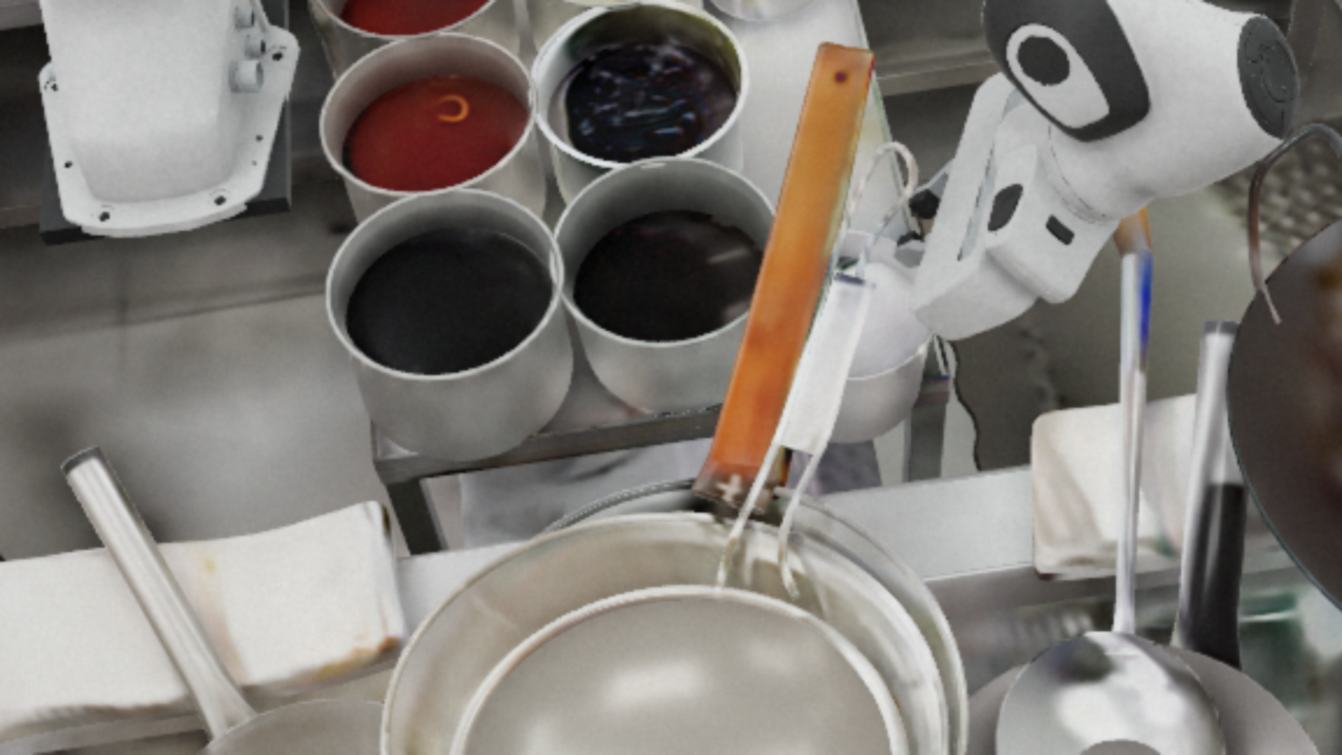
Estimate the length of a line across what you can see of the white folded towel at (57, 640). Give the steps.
Physical span ≈ 11.6 cm
Edges: (42, 557), (75, 733)
Span in the image = √((75 - 42)² + (733 - 557)²) = 179 px
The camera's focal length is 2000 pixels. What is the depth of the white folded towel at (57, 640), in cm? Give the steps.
Depth = focal length · physical span / span in the image = 2000 · 11.6 / 179 = 129.6 cm
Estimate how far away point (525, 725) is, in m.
1.13
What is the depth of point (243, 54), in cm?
140.6
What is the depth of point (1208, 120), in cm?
110.7
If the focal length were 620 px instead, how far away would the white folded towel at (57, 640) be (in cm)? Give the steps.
Depth = focal length · physical span / span in the image = 620 · 11.6 / 179 = 40.2 cm
